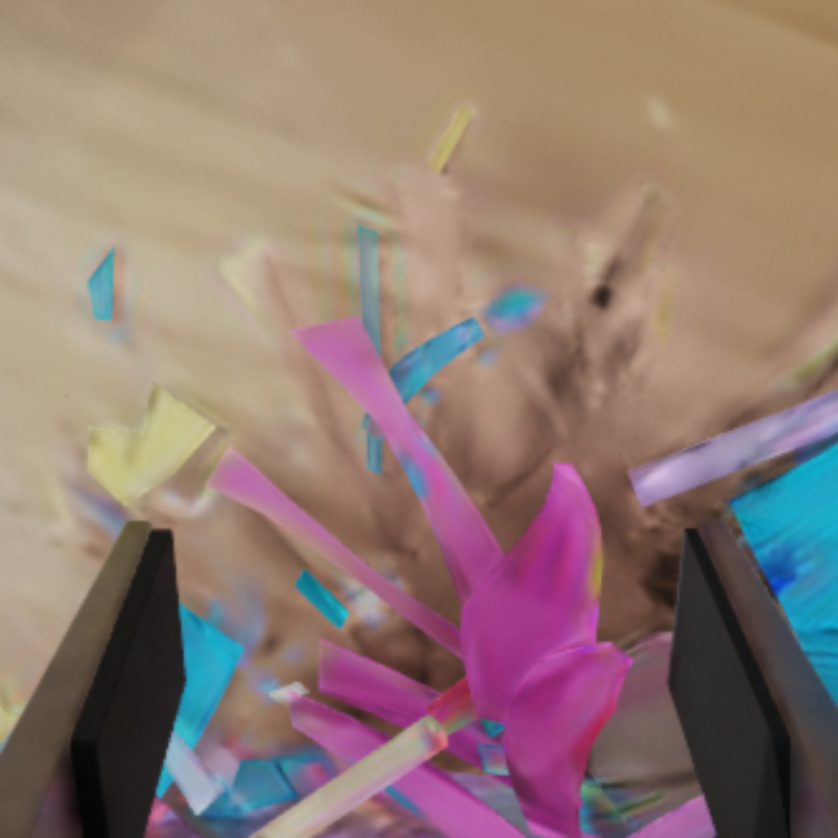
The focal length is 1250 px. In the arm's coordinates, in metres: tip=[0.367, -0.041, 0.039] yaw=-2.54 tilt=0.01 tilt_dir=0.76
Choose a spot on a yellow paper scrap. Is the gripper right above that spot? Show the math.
Yellow paper scrap: at (134, 466)
Going straight down, the gripper lands at: (424, 565)
Offset right in the image: about -0.045 m
Offset up in the image: about 0.019 m
Image right, in the arm's axes = (cos(yaw), sin(yaw)) = (cos(-2.54), sin(-2.54)) = (-0.824, -0.566)
Image up, in the arm's axes = (-sin(yaw), cos(yaw)) = (0.566, -0.824)
Move = offset right * image right + offset up * image up = -0.045 * (-0.824, -0.566) + 0.019 * (0.566, -0.824) = (0.048, 0.010) m
Target = tip + move = (0.367, -0.041) + (0.048, 0.010) = (0.415, -0.031) m
Distance to move = sqrt(0.048^2 + 0.010^2) = 0.049 m
Lined up (within 0.02 m)? 0.049 >= 0.02, so no
